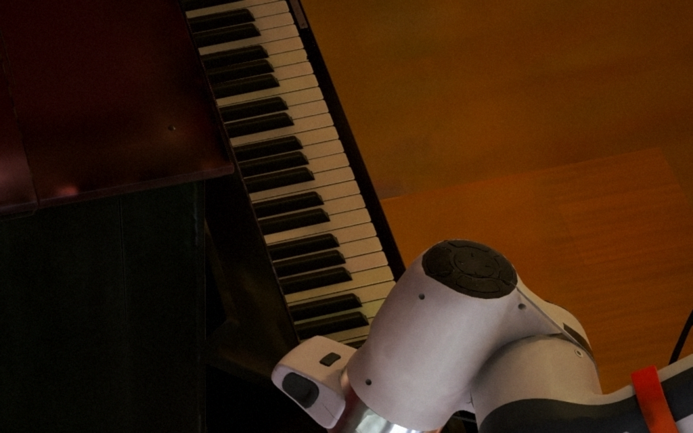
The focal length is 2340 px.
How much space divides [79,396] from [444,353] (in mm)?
681

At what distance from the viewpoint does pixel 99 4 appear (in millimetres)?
2212

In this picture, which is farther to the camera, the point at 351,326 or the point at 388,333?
the point at 351,326

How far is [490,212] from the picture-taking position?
382.8cm

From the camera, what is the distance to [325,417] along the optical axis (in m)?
1.757

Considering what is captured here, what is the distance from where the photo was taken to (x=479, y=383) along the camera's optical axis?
172.7 cm

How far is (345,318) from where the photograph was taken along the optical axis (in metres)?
2.673

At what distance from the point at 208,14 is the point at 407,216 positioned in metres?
0.874

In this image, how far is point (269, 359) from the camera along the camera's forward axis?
250.1cm

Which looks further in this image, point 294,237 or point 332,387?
point 294,237

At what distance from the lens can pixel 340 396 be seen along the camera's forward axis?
1.746m

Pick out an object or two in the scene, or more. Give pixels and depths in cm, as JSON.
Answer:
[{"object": "white piano key", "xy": [297, 55], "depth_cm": 297.6}]

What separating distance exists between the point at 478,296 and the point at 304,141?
122.1 cm

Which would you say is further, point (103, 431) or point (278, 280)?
point (278, 280)

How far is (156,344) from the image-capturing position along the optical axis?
2.257m

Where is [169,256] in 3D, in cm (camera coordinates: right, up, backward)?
(-16.4, -3.7, -216.8)

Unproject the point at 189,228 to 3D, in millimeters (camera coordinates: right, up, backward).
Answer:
(-144, -11, -2147)

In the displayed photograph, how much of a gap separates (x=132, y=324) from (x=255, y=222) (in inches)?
19.23
